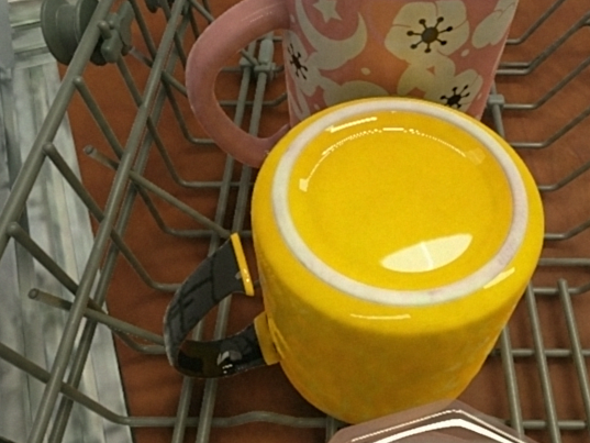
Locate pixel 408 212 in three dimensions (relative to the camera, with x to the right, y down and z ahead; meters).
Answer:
(0.031, -0.002, 0.137)

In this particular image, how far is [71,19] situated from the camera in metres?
0.202

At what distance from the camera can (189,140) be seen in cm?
28.3

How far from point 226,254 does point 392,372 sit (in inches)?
2.20

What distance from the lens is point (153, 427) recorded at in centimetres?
20.7

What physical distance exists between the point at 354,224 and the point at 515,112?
195 mm

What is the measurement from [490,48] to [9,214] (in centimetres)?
15.3

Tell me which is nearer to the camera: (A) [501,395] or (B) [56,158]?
(B) [56,158]

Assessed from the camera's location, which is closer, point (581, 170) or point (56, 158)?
point (56, 158)

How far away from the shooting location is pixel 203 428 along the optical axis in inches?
7.55

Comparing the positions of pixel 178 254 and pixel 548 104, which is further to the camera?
pixel 548 104

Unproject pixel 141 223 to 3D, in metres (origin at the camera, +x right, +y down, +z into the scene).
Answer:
(-0.073, 0.002, 0.266)

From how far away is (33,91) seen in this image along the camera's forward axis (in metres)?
0.358

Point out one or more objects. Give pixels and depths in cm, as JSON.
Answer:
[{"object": "yellow cup", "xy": [407, 259], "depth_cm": 12.9}, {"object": "grey wire dish rack", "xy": [85, 43], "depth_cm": 19.2}]

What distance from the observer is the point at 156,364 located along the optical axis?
0.222 metres

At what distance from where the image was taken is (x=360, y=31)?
0.156m

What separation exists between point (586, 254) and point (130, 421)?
0.692ft

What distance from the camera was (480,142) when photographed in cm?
14.6
